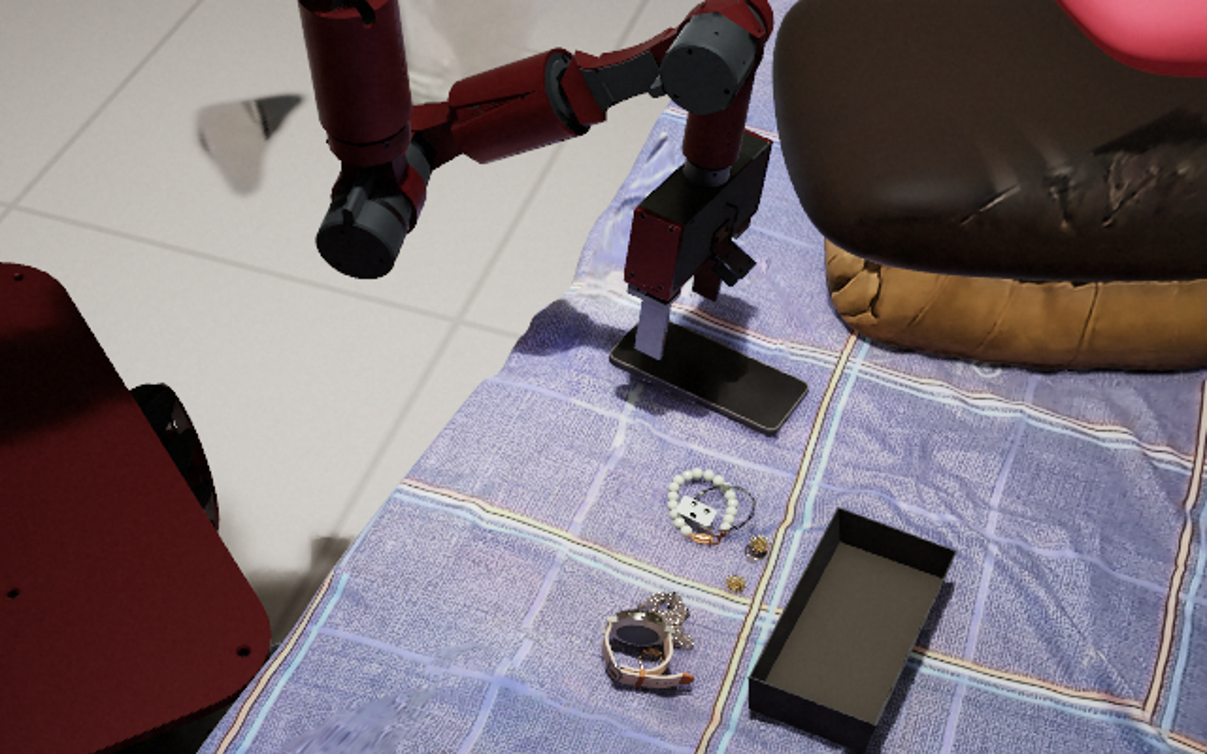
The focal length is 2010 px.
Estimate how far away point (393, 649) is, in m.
1.49
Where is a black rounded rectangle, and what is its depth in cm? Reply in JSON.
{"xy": [721, 370], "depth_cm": 174.7}
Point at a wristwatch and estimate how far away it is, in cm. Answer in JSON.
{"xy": [657, 628], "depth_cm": 149.2}
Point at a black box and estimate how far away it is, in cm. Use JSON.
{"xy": [836, 662], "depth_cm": 152.5}
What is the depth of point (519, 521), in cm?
159.3
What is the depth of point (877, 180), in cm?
173.2
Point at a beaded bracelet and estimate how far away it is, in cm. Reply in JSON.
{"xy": [683, 528], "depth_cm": 160.7}
